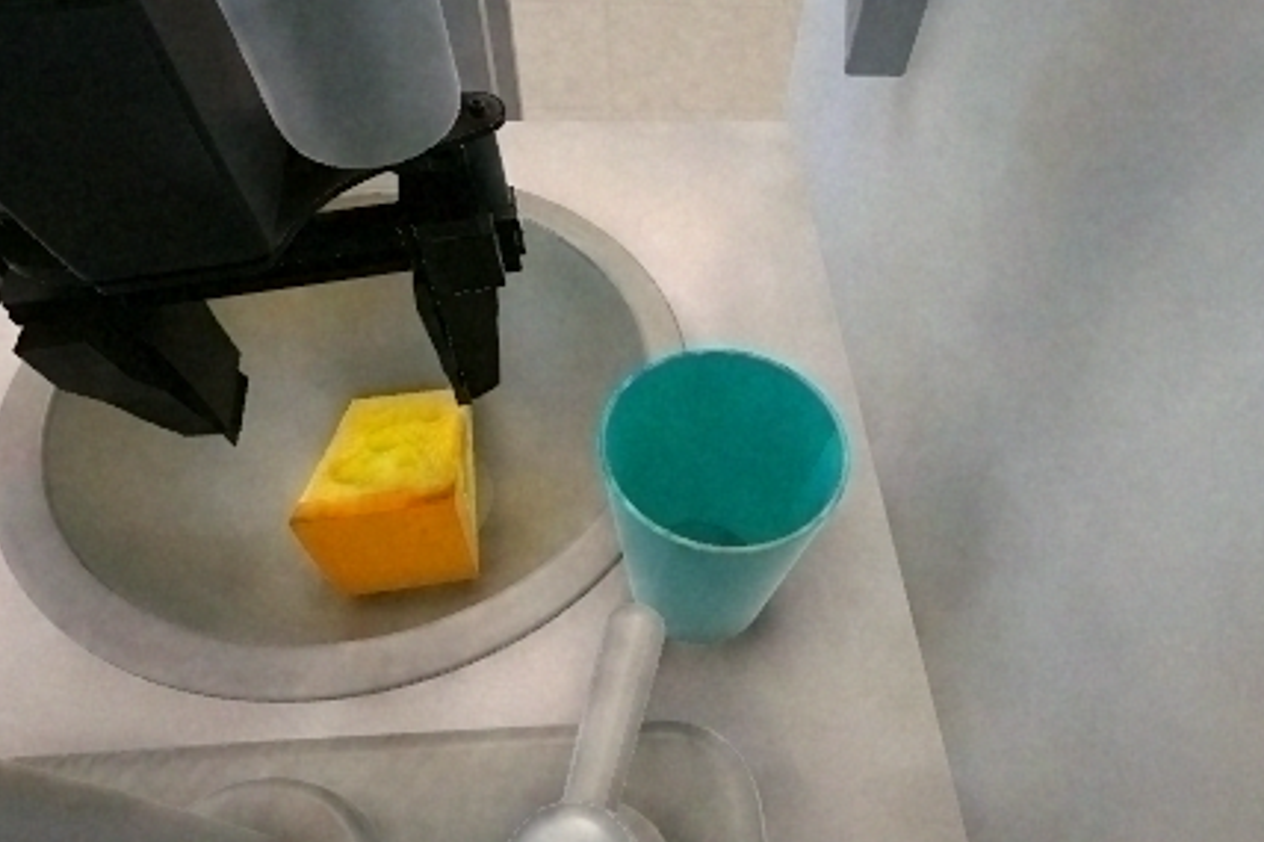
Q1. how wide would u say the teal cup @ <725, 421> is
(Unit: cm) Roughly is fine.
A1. 4 cm

